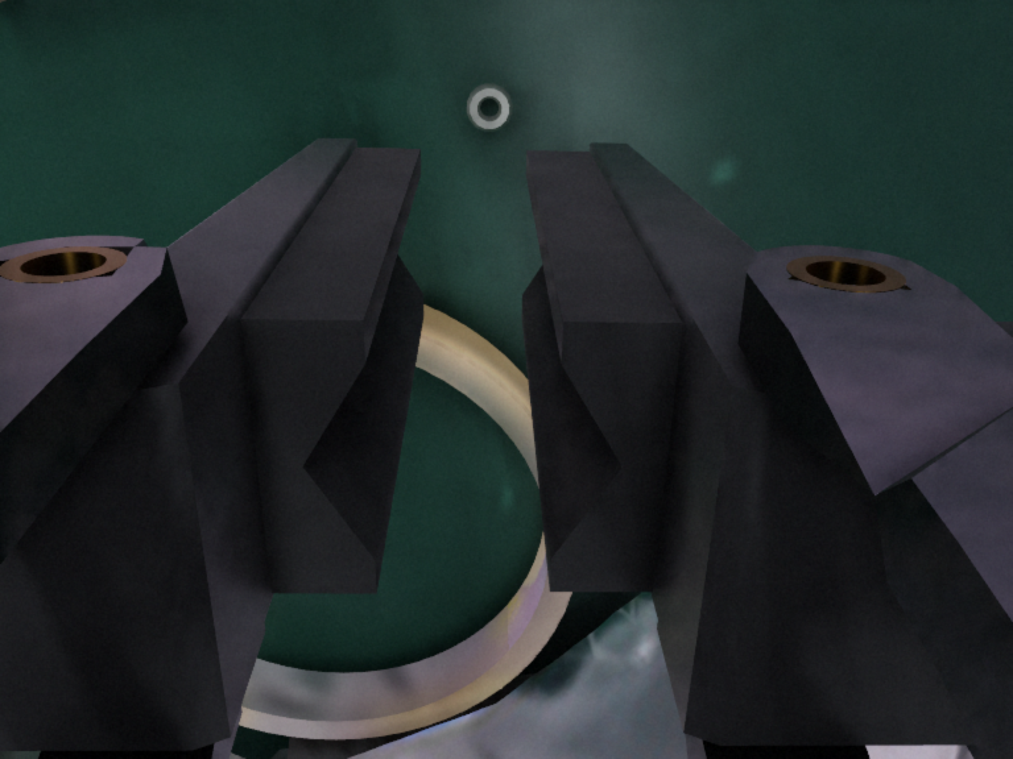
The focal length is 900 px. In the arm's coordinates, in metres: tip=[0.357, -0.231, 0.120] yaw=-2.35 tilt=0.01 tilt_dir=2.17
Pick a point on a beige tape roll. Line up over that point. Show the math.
Beige tape roll: at (321, 705)
Going straight down, the gripper lands at: (476, 177)
Error right in the picture: about -0.029 m
Error up in the picture: about -0.099 m
Picture right, in the arm's axes = (cos(yaw), sin(yaw)) = (cos(-2.35), sin(-2.35)) = (-0.703, -0.711)
Picture up, in the arm's axes = (-sin(yaw), cos(yaw)) = (0.711, -0.703)
Move = error right * picture right + error up * picture up = -0.029 * (-0.703, -0.711) + (-0.099) * (0.711, -0.703) = (-0.050, 0.090) m
Goal = tip + move = (0.357, -0.231) + (-0.050, 0.090) = (0.307, -0.141) m
Distance to move = sqrt((-0.050)^2 + 0.090^2) = 0.103 m
Lined up before moving (within 0.02 m)? 0.103 >= 0.02, so no
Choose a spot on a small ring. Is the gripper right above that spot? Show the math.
Small ring: at (501, 96)
Going straight down, the gripper lands at: (476, 177)
Error right in the picture: about 0.004 m
Error up in the picture: about 0.013 m
Picture right, in the arm's axes = (cos(yaw), sin(yaw)) = (cos(-2.35), sin(-2.35)) = (-0.703, -0.711)
Picture up, in the arm's axes = (-sin(yaw), cos(yaw)) = (0.711, -0.703)
Move = error right * picture right + error up * picture up = 0.004 * (-0.703, -0.711) + 0.013 * (0.711, -0.703) = (0.006, -0.012) m
Goal = tip + move = (0.357, -0.231) + (0.006, -0.012) = (0.363, -0.243) m
Distance to move = sqrt(0.006^2 + (-0.012)^2) = 0.013 m
Lined up (within 0.02 m)? 0.013 < 0.02, so yes
